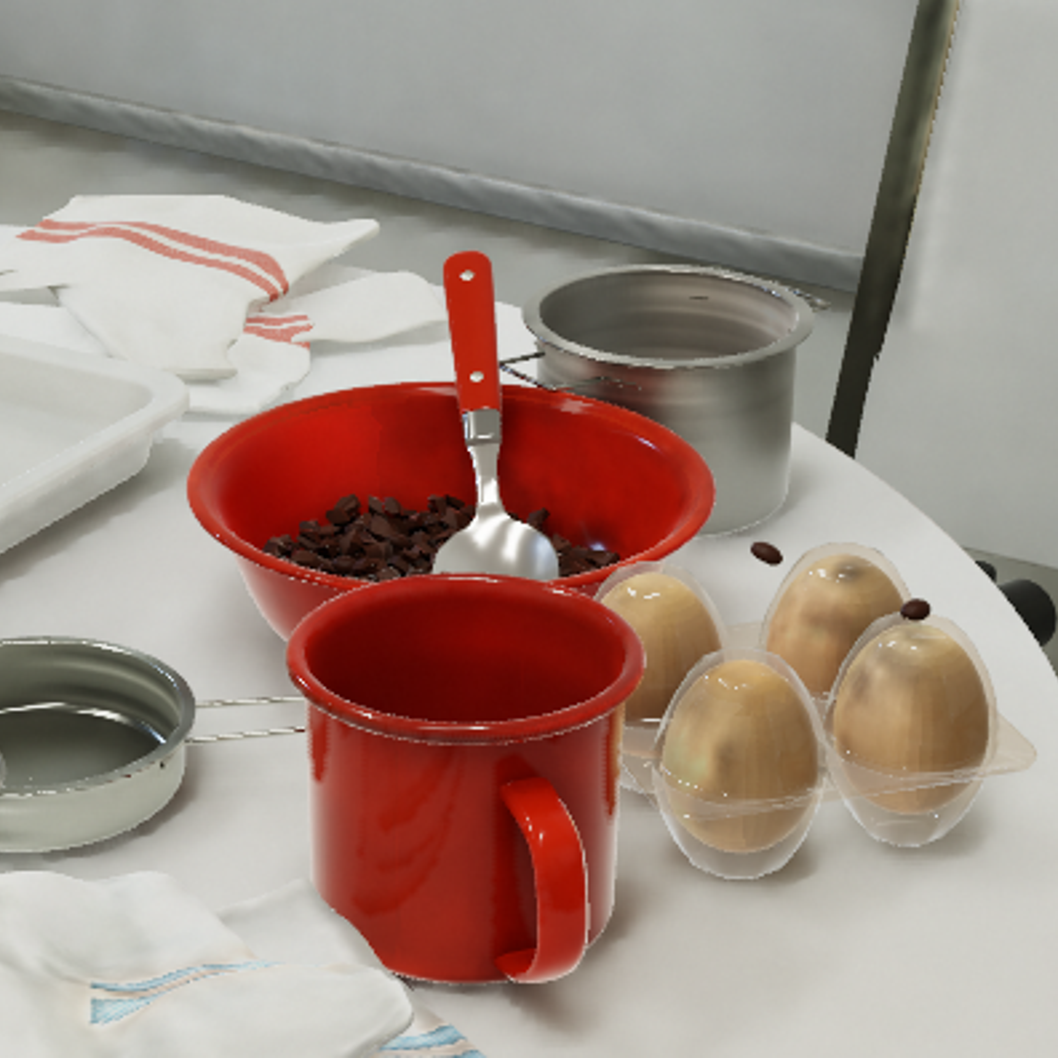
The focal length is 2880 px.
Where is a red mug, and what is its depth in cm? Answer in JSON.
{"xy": [466, 877], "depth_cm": 72.4}
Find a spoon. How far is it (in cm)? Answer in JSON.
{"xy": [538, 557], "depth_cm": 91.0}
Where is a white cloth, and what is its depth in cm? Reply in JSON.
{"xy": [145, 311], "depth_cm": 116.7}
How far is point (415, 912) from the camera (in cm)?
73.2
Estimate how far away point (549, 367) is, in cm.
98.6
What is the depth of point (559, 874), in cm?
69.6
